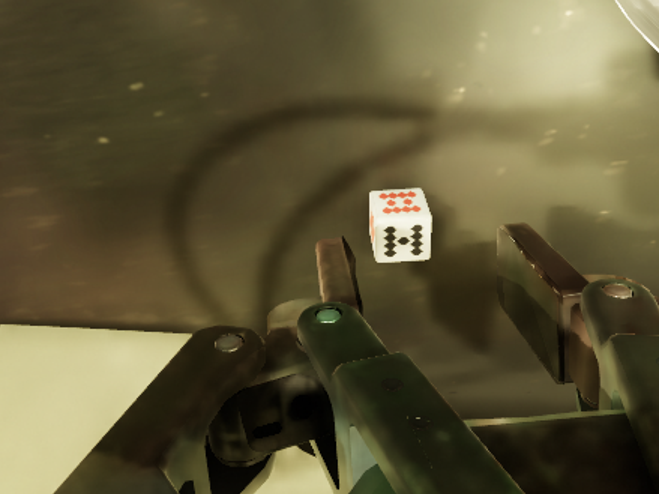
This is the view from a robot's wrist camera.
Input: Along the viewing direction, how far away is the surface at <60, 307>? Round it.
Output: 0.22 m
Input: Compare the depth of the surface at <392, 460> and the white die @ <397, 207>. Which is farther?
Output: the white die @ <397, 207>
Input: How far back from the lens is the surface at <323, 377>? Round it.
Output: 0.11 m
Input: What's the camera's distance to the surface at <219, 108>? Round it.
Output: 0.19 m
Input: Please verify whether the lens is less than 0.4 m from the surface at <445, 48>.
Output: yes
Input: Distance from the white die @ <397, 207> to the surface at <445, 48>? Round it.
Output: 0.05 m
